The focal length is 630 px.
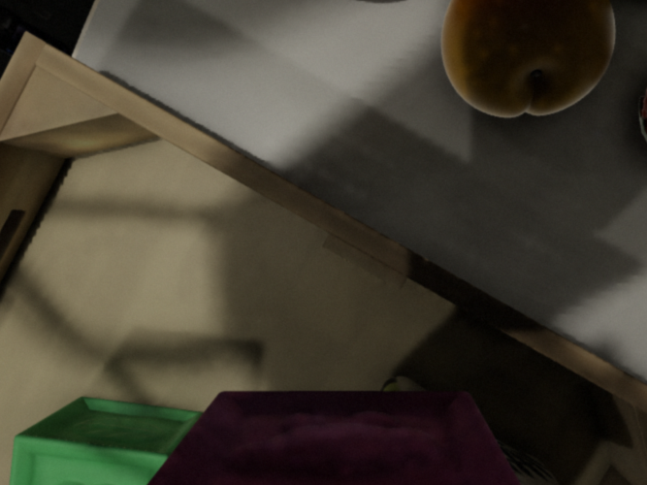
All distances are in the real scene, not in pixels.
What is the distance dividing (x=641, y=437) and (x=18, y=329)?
0.823 ft

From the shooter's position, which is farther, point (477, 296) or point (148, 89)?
point (148, 89)

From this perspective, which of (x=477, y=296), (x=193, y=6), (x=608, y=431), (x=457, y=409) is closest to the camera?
(x=457, y=409)

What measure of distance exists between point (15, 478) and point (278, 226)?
13.3cm

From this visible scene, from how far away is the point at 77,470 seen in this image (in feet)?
0.743

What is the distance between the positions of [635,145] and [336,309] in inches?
5.67

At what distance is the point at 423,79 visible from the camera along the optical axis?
26.6 centimetres

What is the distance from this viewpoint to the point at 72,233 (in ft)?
0.899

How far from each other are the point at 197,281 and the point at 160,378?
0.147ft

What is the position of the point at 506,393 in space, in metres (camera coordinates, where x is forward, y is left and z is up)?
(0.261, -0.078, -0.064)

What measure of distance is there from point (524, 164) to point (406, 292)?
2.88 inches

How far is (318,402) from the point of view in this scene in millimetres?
130

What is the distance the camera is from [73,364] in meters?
0.275

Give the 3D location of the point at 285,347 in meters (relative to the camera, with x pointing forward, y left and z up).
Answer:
(0.268, 0.016, -0.045)

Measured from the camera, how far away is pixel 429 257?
26.7cm

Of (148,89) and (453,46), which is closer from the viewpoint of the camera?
(453,46)

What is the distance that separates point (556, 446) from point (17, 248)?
24.3 centimetres

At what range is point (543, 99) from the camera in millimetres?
225

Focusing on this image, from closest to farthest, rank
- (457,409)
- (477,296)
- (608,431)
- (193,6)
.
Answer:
1. (457,409)
2. (477,296)
3. (608,431)
4. (193,6)

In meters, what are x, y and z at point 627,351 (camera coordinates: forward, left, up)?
(0.261, -0.130, -0.047)

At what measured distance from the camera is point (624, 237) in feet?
0.856

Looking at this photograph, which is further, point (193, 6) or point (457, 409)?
point (193, 6)

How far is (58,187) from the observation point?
274 millimetres
